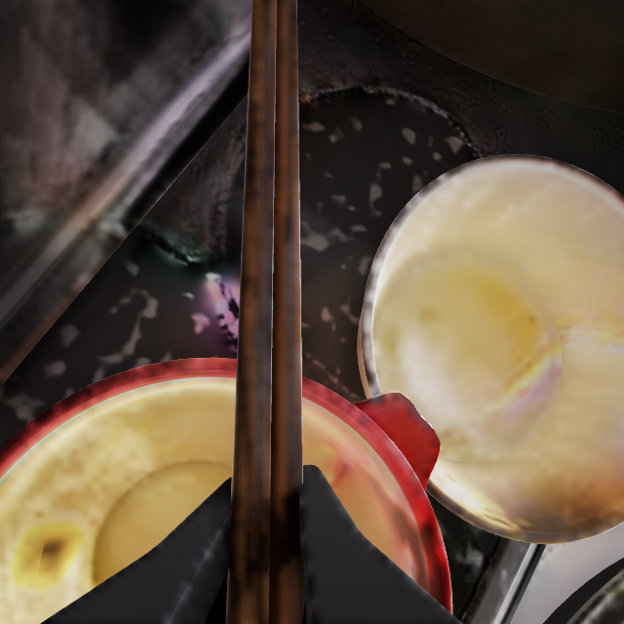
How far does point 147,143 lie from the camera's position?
202mm

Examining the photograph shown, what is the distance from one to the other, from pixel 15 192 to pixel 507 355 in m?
0.197

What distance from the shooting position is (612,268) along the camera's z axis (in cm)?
20.7

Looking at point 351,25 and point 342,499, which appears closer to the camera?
point 342,499

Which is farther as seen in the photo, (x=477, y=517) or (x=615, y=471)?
(x=615, y=471)

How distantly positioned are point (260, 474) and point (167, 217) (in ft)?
0.475

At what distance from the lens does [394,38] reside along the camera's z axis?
0.252 m

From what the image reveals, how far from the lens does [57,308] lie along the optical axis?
17.8cm

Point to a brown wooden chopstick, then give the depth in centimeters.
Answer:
(284, 604), 8.9 centimeters

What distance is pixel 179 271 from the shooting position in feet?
0.695

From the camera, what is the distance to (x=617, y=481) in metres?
0.186

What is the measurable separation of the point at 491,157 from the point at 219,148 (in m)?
0.104

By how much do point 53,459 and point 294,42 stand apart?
0.126m

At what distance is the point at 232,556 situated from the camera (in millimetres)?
89

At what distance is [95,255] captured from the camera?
0.599 feet

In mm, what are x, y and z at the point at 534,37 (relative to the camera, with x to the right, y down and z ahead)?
(85, -105, 217)

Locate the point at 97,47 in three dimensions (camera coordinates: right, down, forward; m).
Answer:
(-0.081, -0.100, 0.214)

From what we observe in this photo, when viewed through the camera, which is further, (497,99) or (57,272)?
(497,99)
